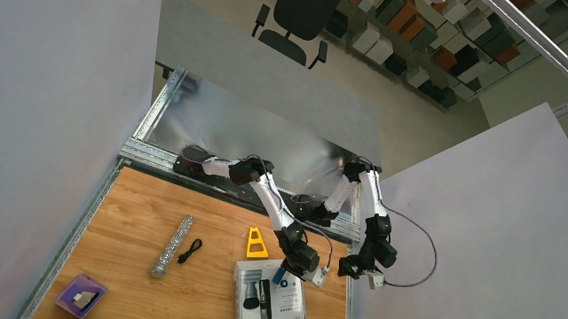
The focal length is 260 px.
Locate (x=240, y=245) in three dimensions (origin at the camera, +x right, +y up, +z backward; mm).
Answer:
(-183, -364, -1096)

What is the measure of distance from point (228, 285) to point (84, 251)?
0.503 m

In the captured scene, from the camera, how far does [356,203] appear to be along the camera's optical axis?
151.9cm

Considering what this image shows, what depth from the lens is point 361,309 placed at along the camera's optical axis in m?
1.216

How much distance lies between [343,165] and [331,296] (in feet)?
2.444

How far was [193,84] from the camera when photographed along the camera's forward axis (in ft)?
4.409

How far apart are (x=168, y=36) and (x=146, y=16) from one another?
2.674 ft

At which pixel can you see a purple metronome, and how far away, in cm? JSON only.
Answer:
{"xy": [79, 288], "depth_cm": 65.7}

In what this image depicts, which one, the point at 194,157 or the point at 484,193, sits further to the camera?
the point at 194,157

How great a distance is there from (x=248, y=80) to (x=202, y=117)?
46.0cm

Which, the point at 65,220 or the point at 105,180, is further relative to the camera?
the point at 105,180

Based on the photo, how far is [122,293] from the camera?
2.770 ft

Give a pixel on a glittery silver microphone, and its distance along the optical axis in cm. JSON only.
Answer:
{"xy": [172, 246], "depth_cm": 93.7}

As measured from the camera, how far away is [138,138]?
1092mm

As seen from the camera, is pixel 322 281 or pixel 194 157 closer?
pixel 322 281

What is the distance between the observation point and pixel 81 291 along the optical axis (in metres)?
0.667

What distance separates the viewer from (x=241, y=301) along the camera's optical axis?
94.3 cm

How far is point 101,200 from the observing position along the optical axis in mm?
963

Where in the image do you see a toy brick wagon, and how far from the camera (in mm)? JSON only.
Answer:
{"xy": [280, 281], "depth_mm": 983}

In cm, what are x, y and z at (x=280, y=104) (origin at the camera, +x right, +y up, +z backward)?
(-2.0, 35.2, -163.7)
